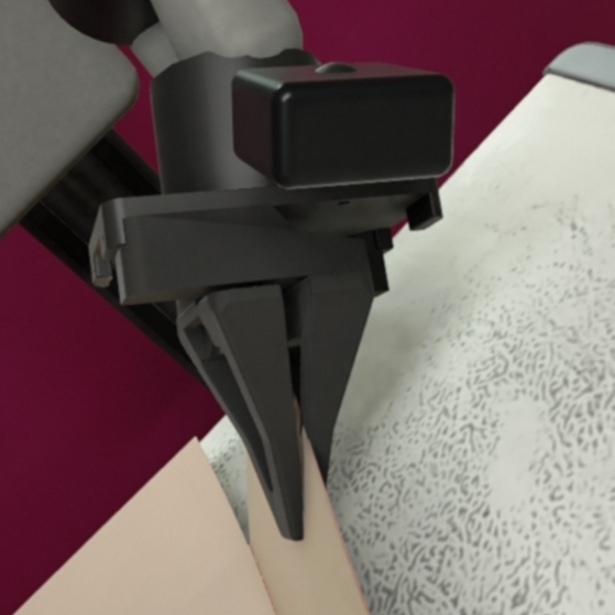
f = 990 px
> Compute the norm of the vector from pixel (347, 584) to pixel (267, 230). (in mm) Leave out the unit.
99
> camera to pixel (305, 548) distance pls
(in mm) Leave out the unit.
293
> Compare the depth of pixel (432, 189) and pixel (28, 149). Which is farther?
pixel (28, 149)
